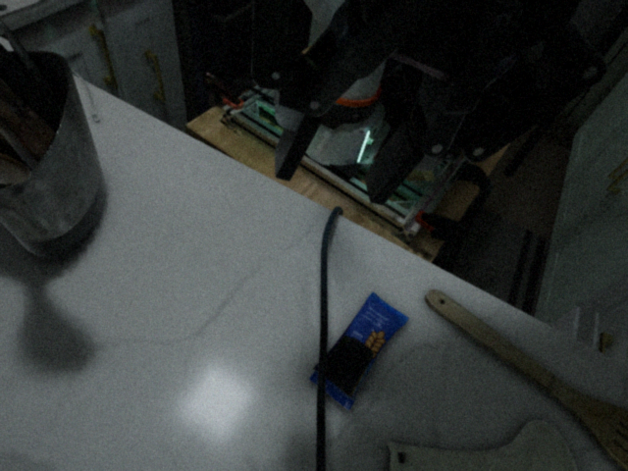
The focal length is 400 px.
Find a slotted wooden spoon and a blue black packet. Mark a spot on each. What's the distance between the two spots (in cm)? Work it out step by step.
Slotted wooden spoon: pixel (592, 414), depth ≈ 43.2 cm
Blue black packet: pixel (344, 366), depth ≈ 41.5 cm
Gap in the image plane ≈ 27.4 cm
Depth gap = 43.2 − 41.5 = 1.7 cm
Distance = √(gap in the image plane² + depth gap²) = √(27.4² + 1.7²) = 27.5 cm
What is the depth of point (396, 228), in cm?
79.6
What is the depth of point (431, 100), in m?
0.168
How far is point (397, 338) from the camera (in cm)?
45.9
